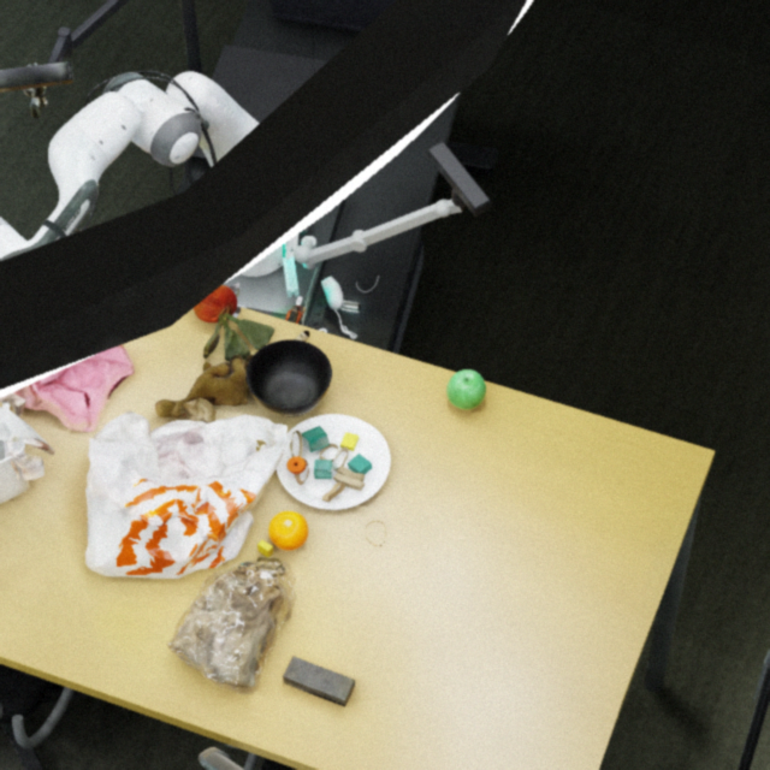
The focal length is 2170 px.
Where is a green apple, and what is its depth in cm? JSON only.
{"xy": [466, 381], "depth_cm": 428.8}
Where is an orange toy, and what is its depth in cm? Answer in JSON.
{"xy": [286, 523], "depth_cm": 411.4}
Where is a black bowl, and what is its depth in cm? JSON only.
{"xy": [295, 377], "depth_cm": 437.7}
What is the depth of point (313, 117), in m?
2.301
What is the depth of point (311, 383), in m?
4.366
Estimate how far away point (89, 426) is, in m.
4.304
